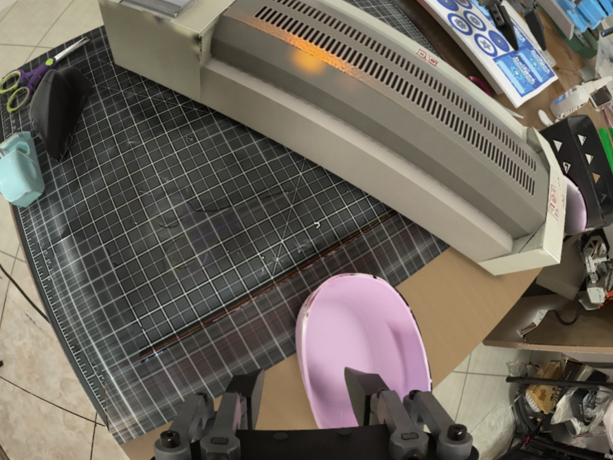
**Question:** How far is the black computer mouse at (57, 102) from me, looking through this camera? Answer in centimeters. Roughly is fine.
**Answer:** Approx. 23 cm

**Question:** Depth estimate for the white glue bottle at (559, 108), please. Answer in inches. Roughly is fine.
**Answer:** Approx. 19 in

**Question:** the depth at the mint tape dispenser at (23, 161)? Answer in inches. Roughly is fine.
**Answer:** Approx. 9 in

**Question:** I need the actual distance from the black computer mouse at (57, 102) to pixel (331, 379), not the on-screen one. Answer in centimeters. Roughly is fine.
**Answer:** Approx. 37 cm

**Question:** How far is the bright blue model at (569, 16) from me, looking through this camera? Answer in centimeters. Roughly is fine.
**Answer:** Approx. 37 cm

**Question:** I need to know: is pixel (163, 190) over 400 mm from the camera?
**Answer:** No

